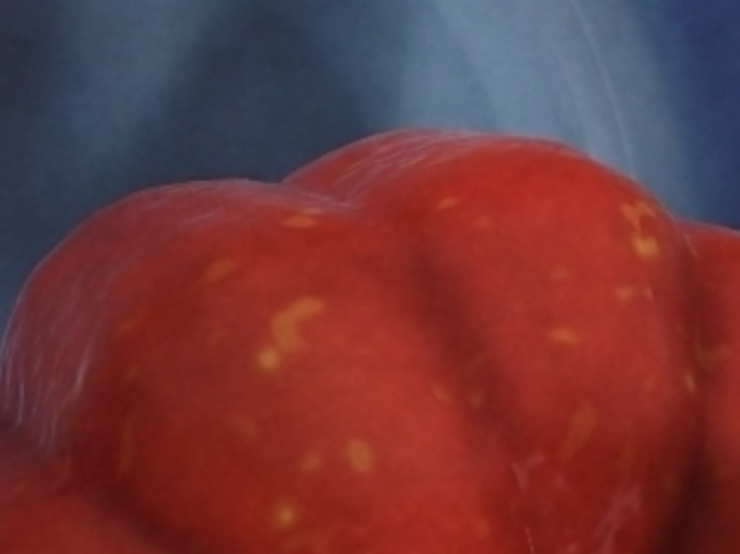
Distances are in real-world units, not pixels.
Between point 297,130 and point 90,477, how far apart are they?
87 millimetres

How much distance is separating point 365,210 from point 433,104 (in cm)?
8.0

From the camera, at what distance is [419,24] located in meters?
0.186

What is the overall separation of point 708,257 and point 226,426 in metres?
0.036

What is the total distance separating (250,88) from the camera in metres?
0.182

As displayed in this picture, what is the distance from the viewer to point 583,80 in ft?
0.623

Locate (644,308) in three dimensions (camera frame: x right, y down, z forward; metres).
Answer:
(0.017, 0.002, 0.104)

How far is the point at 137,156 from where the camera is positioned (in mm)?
179

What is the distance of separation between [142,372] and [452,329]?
1.8 centimetres

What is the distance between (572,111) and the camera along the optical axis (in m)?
0.191

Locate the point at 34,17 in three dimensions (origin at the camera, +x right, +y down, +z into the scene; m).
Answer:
(-0.034, -0.026, 0.174)

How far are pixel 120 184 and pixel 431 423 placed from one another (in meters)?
0.088

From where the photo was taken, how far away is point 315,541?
0.096 meters

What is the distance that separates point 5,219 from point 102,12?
0.076ft

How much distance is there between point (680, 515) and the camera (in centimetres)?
10.3

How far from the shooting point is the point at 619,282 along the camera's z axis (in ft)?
0.339

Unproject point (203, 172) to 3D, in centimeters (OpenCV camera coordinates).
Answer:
(-1.7, -1.1, 18.1)

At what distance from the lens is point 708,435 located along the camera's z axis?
10.5cm
